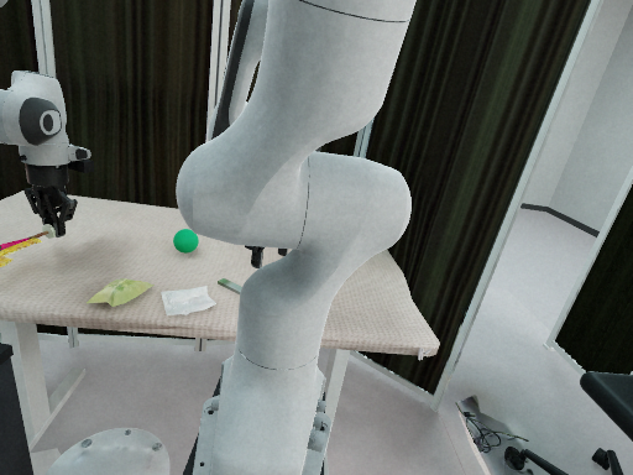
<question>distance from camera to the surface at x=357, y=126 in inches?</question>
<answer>12.1 inches.</answer>
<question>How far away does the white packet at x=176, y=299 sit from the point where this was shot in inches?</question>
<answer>30.1 inches.</answer>
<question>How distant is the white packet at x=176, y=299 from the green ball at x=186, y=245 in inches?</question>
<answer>8.6 inches.</answer>
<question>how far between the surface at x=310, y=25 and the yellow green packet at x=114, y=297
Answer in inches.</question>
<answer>26.3 inches.</answer>
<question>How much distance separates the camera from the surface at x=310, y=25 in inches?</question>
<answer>9.9 inches.</answer>
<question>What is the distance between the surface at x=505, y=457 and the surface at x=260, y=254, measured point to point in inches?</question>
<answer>51.4 inches.</answer>
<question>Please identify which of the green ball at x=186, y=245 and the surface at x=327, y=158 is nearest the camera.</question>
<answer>The surface at x=327, y=158.</answer>
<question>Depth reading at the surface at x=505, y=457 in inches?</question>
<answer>53.9 inches.</answer>
